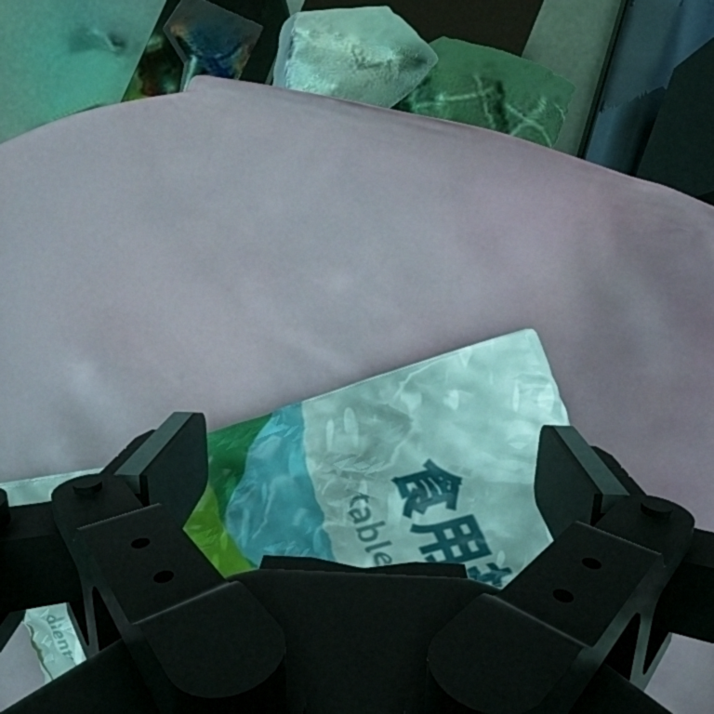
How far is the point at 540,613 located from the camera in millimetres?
67

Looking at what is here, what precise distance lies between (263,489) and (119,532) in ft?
0.363

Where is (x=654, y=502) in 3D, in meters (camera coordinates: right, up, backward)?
(0.052, -0.025, -0.100)

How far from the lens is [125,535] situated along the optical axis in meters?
0.081

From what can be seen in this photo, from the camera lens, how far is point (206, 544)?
18.8 cm

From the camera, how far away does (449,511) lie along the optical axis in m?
0.193

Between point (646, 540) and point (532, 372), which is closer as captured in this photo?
point (646, 540)

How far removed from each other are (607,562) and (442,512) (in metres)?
0.118

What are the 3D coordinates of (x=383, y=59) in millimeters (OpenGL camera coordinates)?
(25, 278, -535)

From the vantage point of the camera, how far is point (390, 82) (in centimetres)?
54.0

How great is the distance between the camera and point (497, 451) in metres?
0.195

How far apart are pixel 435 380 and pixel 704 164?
1.071 feet

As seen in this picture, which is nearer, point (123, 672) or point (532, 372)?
point (123, 672)

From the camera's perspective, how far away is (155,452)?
12.1 cm

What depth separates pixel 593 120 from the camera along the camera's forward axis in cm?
72.2

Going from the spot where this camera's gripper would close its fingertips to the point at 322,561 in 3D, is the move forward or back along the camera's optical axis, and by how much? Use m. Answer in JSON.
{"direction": "back", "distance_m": 0.066}

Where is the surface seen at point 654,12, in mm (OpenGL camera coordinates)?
(319, 370, -615)

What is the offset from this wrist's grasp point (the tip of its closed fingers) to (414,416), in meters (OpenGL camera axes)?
(0.015, 0.003, -0.039)

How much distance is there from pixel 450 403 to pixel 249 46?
659 millimetres

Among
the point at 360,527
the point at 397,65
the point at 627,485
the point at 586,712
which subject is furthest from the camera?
the point at 397,65

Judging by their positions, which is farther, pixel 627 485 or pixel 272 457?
pixel 272 457

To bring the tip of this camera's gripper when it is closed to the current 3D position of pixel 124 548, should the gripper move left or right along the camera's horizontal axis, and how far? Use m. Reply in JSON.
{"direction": "left", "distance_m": 0.035}

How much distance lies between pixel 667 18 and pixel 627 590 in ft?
2.229

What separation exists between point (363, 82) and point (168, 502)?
19.78 inches

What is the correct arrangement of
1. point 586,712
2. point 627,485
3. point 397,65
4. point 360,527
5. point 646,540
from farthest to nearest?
1. point 397,65
2. point 360,527
3. point 627,485
4. point 646,540
5. point 586,712

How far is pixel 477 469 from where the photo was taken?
193 mm

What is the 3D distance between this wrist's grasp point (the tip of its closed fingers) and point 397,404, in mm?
41
